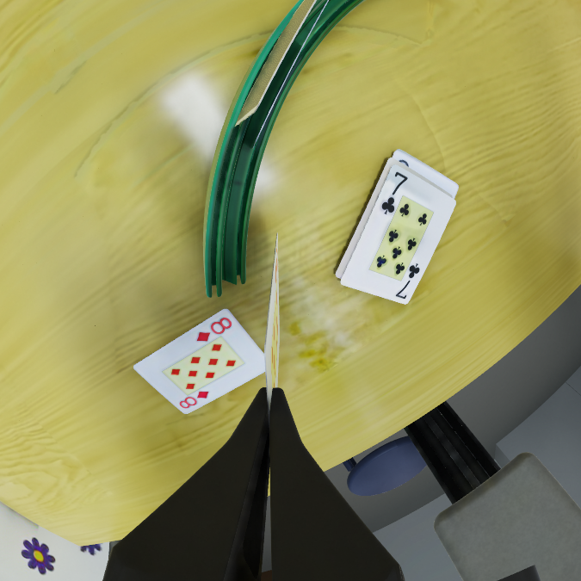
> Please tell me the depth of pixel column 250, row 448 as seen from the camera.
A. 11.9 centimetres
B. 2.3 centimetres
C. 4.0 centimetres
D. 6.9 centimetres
D
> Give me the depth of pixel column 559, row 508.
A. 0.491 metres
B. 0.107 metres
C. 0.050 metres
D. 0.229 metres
D
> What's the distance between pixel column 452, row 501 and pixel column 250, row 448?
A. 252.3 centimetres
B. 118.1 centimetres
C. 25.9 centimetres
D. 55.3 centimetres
D
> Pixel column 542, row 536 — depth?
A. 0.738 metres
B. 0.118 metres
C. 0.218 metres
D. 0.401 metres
C
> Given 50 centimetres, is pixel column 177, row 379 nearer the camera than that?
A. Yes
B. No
A
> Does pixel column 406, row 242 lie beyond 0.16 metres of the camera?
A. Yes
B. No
A
